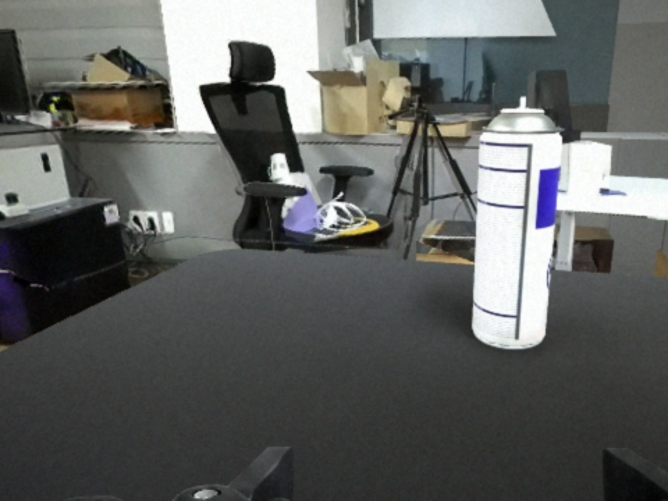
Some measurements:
Hand frame: the point at 498,329's up/down offset from the tool axis?
Up: 1.3 inches.

Distance from the jaw tips to the point at 626,422 along the approach axis?
6.1 inches.

What three-part shift, in the hand's frame, reaches the point at 544,359?
Right: 3.7 inches, up: 0.4 inches and forward: 8.8 inches.

sideways move needed to align with the point at 498,329?
Right: 2.4 inches.

